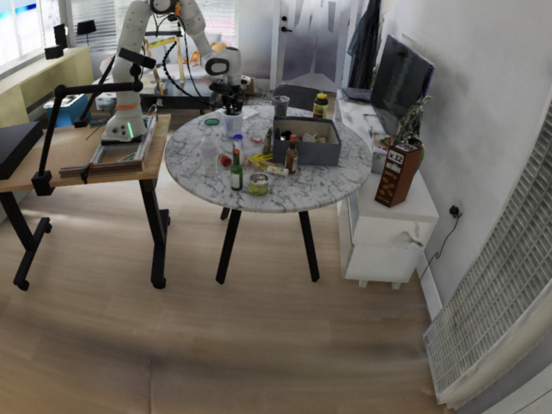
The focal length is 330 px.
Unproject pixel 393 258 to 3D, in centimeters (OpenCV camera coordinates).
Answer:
(62.2, 27.4, 166.4)

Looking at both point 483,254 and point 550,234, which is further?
point 483,254

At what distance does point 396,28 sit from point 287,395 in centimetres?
287.3

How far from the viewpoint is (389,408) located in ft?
4.262

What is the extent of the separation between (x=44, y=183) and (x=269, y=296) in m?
1.300

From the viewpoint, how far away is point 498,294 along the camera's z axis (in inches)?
36.79

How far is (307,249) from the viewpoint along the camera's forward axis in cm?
179.6

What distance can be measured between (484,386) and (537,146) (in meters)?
1.010

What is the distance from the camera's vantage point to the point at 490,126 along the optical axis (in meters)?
1.254

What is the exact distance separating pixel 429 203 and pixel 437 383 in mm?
887

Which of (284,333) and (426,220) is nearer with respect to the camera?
(426,220)

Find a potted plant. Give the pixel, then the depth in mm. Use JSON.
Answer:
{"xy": [401, 131], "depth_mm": 1450}

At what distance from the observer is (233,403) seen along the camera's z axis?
1316mm

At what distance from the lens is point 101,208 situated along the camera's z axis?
2.308 m

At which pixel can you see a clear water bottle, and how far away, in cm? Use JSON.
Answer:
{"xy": [208, 152], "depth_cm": 131.0}

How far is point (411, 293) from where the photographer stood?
184.9cm

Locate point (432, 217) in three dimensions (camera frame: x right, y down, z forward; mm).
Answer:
(757, 57, 1471)

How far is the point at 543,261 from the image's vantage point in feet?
2.394

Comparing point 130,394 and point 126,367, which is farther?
point 126,367
